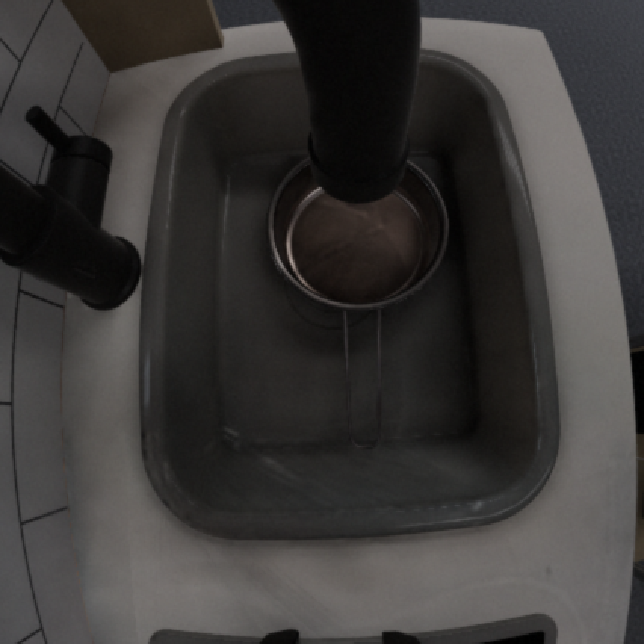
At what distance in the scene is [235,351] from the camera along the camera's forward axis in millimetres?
247

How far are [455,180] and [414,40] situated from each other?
0.205 meters

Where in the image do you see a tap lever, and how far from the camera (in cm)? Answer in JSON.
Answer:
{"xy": [85, 150], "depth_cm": 15.3}

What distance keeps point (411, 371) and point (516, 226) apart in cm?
10.0

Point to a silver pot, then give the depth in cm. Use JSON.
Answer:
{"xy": [396, 253], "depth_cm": 25.0}

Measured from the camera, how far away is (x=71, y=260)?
0.473 feet

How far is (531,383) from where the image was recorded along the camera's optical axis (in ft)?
0.551

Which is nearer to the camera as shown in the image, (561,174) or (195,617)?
(195,617)

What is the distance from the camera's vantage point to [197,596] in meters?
0.161

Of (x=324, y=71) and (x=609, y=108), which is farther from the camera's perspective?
(x=609, y=108)

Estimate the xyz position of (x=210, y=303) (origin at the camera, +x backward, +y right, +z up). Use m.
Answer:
(-0.242, -0.064, 0.011)

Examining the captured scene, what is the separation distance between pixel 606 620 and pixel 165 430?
233 mm

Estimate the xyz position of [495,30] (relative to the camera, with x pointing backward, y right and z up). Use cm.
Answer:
(-21.1, 10.3, 18.3)

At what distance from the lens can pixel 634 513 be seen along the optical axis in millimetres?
154

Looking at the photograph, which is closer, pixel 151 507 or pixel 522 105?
pixel 151 507

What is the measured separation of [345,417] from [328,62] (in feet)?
0.647

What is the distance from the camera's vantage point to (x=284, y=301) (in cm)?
25.1

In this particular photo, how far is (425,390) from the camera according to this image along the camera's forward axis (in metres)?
0.235

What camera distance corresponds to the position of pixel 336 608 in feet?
0.515
